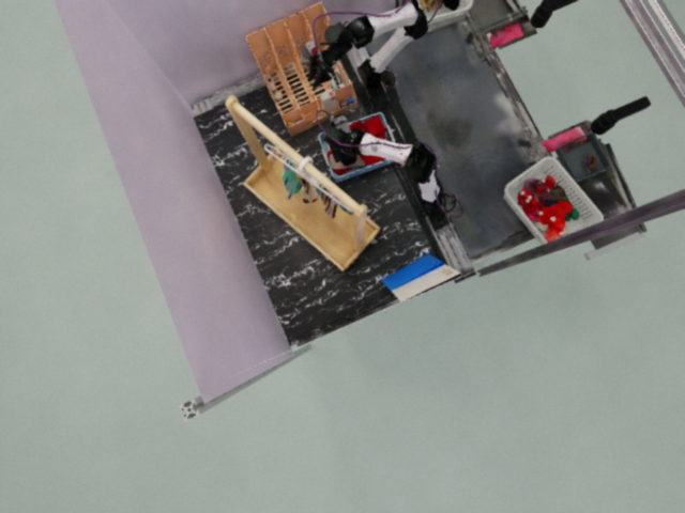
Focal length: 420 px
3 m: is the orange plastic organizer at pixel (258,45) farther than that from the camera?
no
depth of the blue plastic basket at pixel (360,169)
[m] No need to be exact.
Its depth is about 1.7 m.
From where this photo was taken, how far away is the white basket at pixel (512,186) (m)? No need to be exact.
I'd estimate 1.7 m.
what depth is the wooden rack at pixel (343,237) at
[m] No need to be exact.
That's 1.8 m.
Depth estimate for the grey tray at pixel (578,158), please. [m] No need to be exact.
The camera is 1.8 m from the grey tray at pixel (578,158).
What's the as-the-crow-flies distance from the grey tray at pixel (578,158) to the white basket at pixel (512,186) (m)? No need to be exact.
My estimate is 0.3 m.
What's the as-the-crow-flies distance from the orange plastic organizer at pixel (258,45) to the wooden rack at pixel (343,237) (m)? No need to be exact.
roughly 0.9 m
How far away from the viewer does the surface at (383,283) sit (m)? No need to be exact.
About 1.8 m from the camera.
